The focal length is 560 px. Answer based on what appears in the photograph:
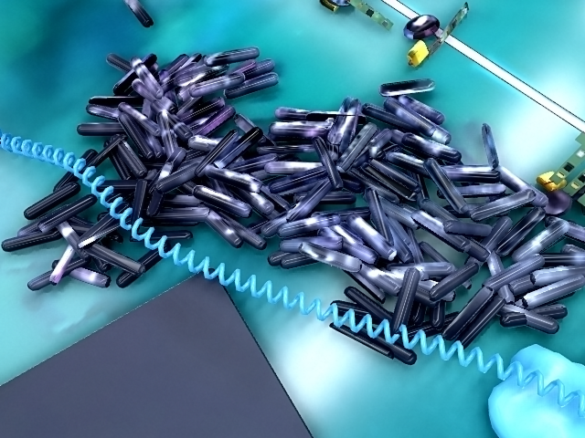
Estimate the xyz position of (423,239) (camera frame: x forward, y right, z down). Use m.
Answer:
(0.246, 0.057, 0.009)

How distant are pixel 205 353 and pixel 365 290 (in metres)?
0.07

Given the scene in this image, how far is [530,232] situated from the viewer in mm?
244

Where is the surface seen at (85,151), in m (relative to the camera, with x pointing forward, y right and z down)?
(0.274, -0.101, -0.033)

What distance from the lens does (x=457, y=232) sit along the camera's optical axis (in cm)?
22.6

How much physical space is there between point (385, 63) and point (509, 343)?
147mm

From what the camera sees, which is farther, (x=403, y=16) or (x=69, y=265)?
(x=403, y=16)

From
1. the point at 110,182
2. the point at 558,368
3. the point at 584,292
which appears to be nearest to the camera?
the point at 558,368

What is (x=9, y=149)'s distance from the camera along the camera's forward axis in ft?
0.88

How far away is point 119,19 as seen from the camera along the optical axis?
0.31 metres

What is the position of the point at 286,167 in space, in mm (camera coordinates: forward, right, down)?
(250, -3, -23)

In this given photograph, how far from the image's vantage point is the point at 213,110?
10.75 inches

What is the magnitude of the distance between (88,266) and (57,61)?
12.0 centimetres

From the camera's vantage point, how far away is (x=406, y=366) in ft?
0.74

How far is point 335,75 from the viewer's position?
11.14 inches

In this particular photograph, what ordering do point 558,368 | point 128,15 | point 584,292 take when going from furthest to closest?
point 128,15 > point 584,292 > point 558,368

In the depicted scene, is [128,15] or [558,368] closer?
[558,368]

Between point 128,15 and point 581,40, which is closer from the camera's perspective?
point 581,40

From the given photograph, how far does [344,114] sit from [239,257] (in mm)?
82

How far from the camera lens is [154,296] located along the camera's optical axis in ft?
0.80

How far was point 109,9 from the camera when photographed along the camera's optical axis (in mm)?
310

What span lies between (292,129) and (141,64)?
8.1 cm

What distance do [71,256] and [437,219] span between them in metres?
0.16
